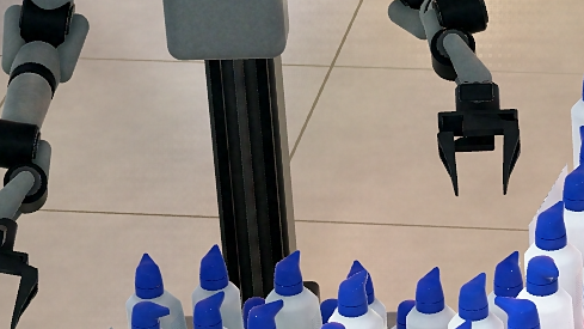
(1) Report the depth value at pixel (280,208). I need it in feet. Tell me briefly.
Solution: The depth at pixel (280,208) is 16.5 ft.
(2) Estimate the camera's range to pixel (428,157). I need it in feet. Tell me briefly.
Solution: The distance from the camera to pixel (428,157) is 20.2 ft.
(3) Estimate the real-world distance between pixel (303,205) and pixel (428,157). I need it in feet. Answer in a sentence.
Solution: In the real scene, pixel (303,205) and pixel (428,157) are separated by 0.9 ft, point to point.
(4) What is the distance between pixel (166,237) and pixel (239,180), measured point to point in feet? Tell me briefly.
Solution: Pixel (166,237) and pixel (239,180) are 3.1 ft apart.
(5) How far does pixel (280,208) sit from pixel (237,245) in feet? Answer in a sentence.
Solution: Taking depth into account, pixel (237,245) and pixel (280,208) are 0.3 ft apart.
